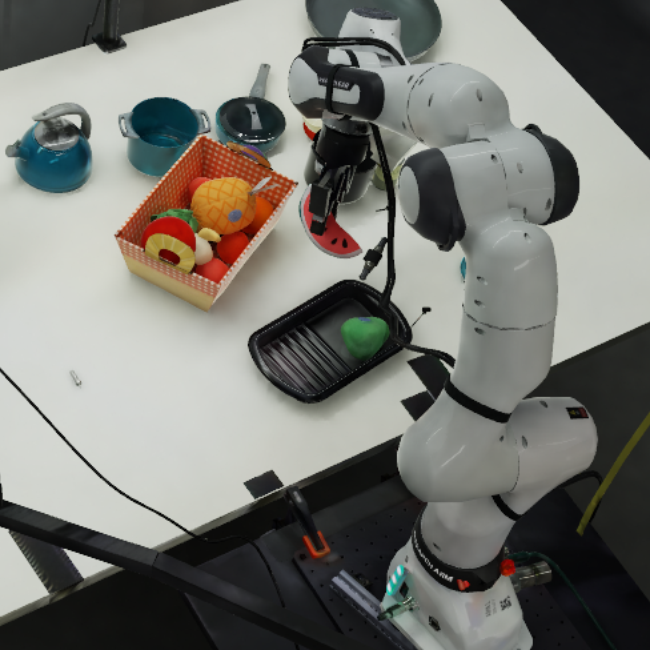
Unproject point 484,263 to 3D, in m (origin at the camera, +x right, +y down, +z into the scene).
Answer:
(0.183, -0.071, 1.947)

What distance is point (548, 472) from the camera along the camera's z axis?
2070 mm

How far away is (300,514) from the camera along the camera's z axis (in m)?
2.41

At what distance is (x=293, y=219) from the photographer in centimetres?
274.1

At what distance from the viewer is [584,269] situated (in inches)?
109.84

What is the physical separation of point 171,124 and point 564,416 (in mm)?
999

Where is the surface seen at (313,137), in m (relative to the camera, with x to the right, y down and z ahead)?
(-0.018, -0.303, 2.735)

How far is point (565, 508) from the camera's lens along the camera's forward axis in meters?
2.54

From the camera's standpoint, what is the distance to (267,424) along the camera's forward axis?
97.80 inches

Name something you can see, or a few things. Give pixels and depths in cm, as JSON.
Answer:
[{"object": "orange plush toy", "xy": [227, 203], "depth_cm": 257.9}, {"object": "watermelon plush toy", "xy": [345, 247], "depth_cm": 255.2}, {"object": "green plush toy", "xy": [361, 342], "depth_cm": 254.5}, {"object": "teal kettle", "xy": [67, 177], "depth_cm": 266.1}, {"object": "teal pot", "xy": [164, 124], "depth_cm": 279.1}]

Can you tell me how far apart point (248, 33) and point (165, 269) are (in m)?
0.64

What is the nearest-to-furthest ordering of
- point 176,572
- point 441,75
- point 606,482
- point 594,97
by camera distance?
point 176,572, point 441,75, point 606,482, point 594,97

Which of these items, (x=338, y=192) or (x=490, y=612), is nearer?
(x=490, y=612)

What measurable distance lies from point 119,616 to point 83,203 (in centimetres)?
83.9

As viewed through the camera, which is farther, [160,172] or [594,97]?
[594,97]

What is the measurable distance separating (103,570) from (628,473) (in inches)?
60.42

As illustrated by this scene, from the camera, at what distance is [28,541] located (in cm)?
229.3

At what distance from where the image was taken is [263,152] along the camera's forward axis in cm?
280.9
